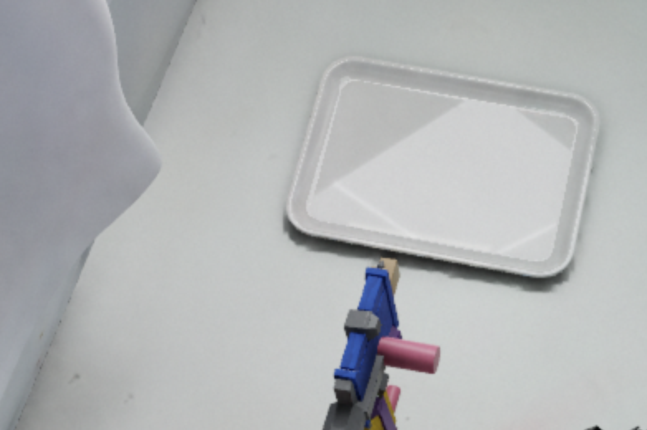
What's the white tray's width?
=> 0.26 metres
